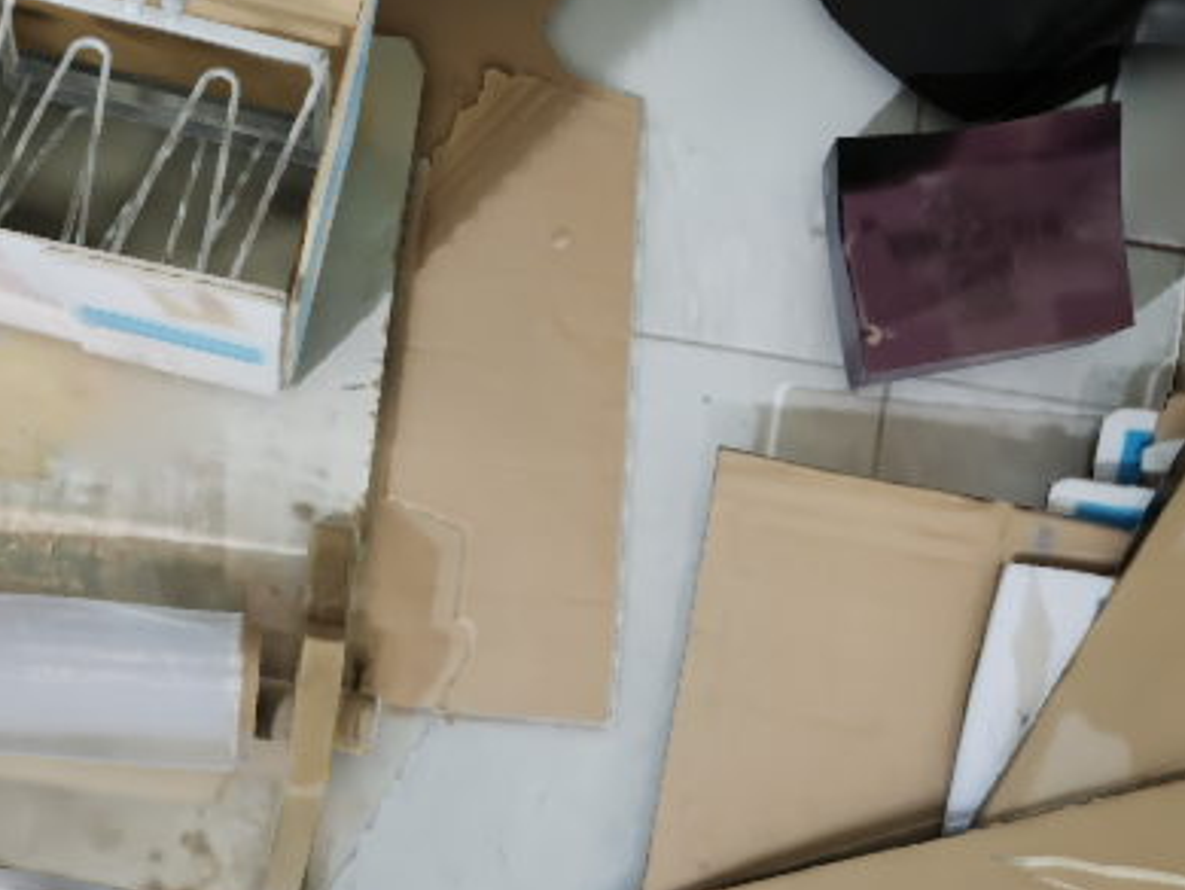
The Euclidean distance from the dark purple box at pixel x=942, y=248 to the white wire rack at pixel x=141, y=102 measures 0.40 m.
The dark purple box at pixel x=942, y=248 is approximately 0.14 m in width.
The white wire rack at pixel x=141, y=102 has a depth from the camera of 1.41 m.
